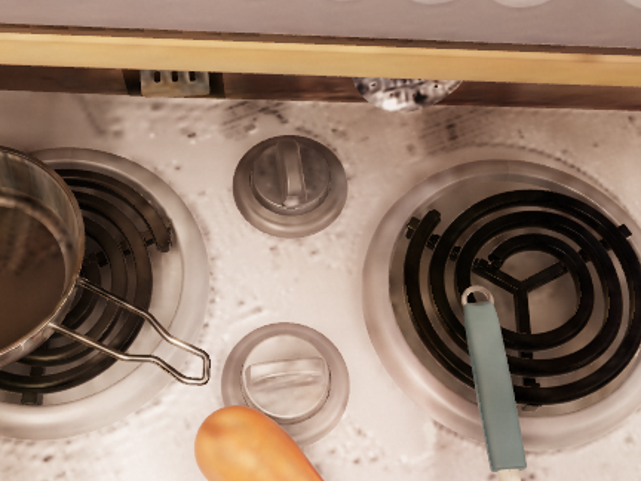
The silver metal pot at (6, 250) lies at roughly 400 mm from the camera.
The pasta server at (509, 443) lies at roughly 368 mm from the camera.
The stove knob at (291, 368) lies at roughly 382 mm from the camera.
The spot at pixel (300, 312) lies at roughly 417 mm from the camera.
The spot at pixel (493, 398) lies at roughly 375 mm from the camera.
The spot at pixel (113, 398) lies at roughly 384 mm from the camera.
